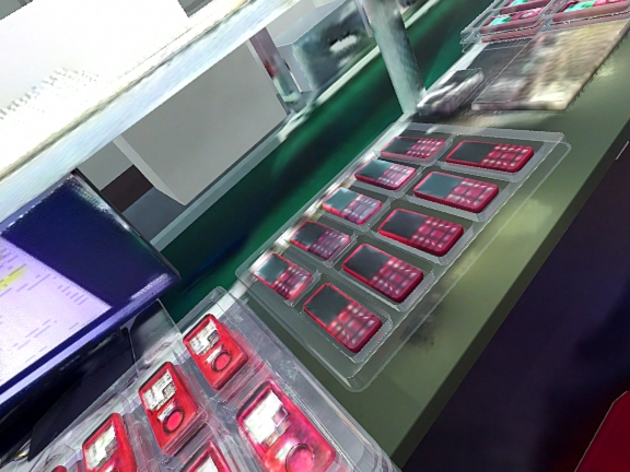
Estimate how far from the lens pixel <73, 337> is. In this image, the depth of pixel <73, 337> is roughly 22.1 in.
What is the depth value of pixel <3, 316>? The picture puts pixel <3, 316> at a depth of 20.0 in.
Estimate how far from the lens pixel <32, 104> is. The distance from the camera to pixel <32, 104> is 17.1 in.
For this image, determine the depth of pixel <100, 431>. Pixel <100, 431> appears at a camera distance of 17.3 in.
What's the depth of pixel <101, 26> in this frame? Along the camera's viewing axis, pixel <101, 26> is 17.9 in out.
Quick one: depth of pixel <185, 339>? The camera is separated from pixel <185, 339> by 19.0 in.
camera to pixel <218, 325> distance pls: Along the camera's viewing axis, pixel <218, 325> is 18.6 in out.
